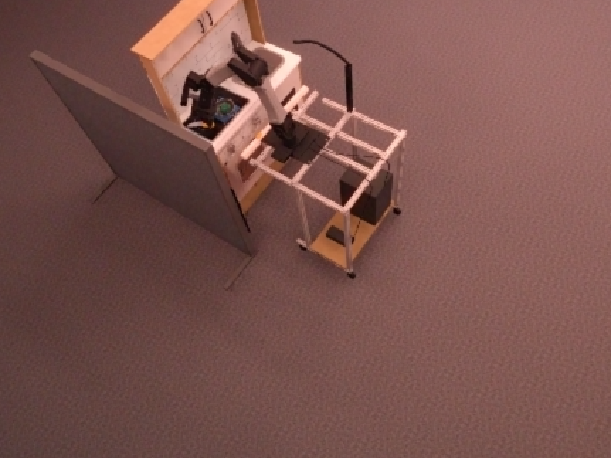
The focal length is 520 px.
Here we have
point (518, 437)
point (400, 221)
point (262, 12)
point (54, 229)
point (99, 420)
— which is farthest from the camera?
point (262, 12)

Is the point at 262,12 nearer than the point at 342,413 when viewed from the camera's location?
No

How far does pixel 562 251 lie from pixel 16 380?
279.1 centimetres

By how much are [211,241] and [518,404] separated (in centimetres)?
170.6

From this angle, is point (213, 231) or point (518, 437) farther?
point (213, 231)

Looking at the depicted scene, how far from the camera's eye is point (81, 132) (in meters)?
3.308

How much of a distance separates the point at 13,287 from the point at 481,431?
8.200ft

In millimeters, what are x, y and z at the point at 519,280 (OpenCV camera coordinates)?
(1042, 249, 2521)

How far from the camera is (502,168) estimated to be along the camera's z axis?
2.851 metres

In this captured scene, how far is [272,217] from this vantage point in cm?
284.7

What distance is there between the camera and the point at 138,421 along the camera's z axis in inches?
93.00

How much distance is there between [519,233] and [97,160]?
2450 mm

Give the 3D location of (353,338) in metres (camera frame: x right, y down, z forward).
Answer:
(0.232, 0.525, 2.459)

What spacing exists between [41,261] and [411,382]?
209.0 centimetres

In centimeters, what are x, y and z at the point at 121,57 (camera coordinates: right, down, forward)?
(-125.0, -115.7, 360.9)

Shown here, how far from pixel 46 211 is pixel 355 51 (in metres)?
2.127

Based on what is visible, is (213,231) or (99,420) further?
(213,231)

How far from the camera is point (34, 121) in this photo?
11.157 feet

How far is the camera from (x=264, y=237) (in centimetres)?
279.0

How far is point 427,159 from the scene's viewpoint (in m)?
2.930

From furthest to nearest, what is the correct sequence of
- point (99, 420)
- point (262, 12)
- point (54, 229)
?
point (262, 12) → point (54, 229) → point (99, 420)

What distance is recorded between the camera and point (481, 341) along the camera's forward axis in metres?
2.390

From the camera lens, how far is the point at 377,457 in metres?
2.181
